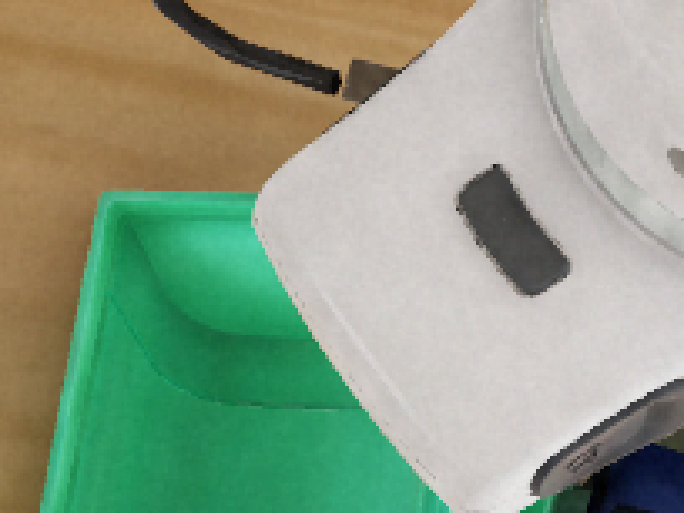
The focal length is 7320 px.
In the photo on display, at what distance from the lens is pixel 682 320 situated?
112.4 cm

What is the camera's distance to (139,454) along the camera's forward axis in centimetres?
141.8

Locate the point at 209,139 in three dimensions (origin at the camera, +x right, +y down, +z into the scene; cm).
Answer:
(-2.6, -2.3, 145.5)

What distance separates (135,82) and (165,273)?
49mm

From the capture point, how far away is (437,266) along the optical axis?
1131mm

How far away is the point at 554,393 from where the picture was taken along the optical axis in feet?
3.689

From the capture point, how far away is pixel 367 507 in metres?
1.411

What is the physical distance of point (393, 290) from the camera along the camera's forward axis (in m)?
1.131

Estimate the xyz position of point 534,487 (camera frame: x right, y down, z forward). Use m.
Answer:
(0.030, 0.036, 1.134)

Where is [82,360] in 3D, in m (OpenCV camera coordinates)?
(-0.050, 0.020, 1.403)

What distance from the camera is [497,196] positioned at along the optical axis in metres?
1.130

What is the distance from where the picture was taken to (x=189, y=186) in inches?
57.12

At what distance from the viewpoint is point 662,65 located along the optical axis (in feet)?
3.533
